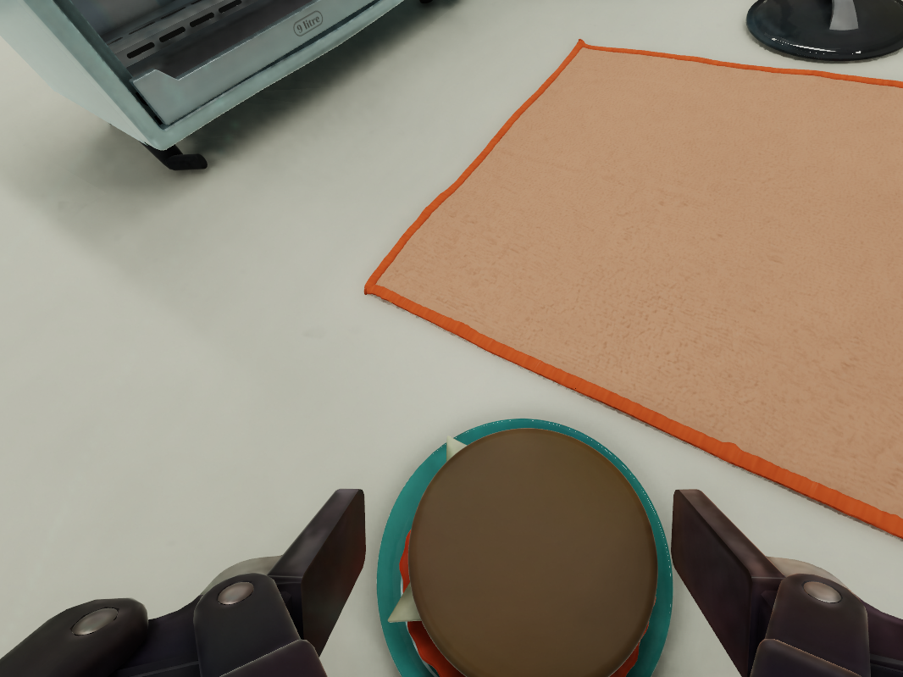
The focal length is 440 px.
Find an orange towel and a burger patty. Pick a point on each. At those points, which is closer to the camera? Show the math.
Orange towel: at (726, 332), depth ~ 19.6 cm
Burger patty: at (578, 561), depth ~ 11.6 cm
Comparison: 11.6 < 19.6
Answer: burger patty
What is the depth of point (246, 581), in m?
0.075
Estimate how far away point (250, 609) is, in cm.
6.8
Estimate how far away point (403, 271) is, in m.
0.239
